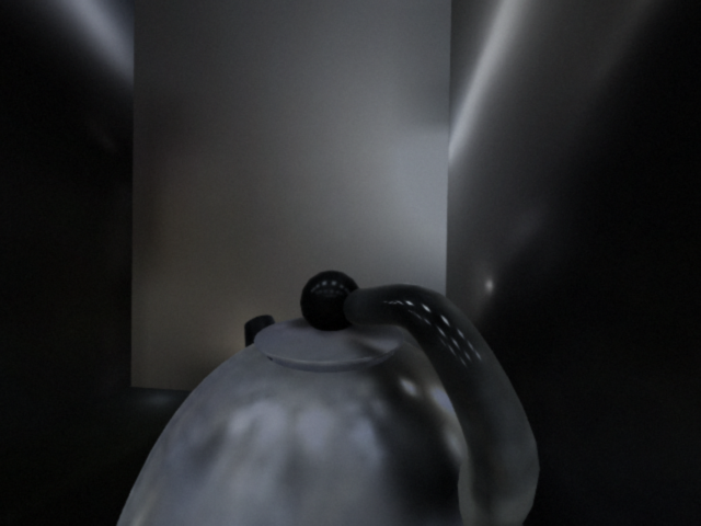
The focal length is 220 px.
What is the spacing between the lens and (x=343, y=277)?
80 millimetres

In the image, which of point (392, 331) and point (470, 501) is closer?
point (470, 501)

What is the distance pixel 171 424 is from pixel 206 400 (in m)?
0.013

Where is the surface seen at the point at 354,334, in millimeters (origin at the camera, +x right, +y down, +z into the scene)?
(1, 25, 76)

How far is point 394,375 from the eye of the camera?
0.210ft

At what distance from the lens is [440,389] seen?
0.218ft

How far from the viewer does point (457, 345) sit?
0.152ft

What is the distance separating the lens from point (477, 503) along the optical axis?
4.2 centimetres

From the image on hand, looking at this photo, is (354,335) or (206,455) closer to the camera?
(206,455)

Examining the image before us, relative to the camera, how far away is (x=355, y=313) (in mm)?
64

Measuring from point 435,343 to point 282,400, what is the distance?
3.9 centimetres

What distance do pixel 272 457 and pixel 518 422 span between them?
48 mm

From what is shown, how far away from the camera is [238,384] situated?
62mm

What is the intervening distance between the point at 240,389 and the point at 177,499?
0.021 meters

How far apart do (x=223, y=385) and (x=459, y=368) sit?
2.46 inches

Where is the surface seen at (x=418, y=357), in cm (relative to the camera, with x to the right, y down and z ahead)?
(2.4, 3.4, 7.9)

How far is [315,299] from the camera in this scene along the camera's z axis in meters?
0.075

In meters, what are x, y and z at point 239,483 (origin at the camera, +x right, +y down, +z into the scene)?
(-0.021, 0.042, 0.042)

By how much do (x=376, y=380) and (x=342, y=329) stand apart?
23mm

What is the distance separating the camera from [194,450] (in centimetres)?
5.0

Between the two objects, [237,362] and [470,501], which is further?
[237,362]
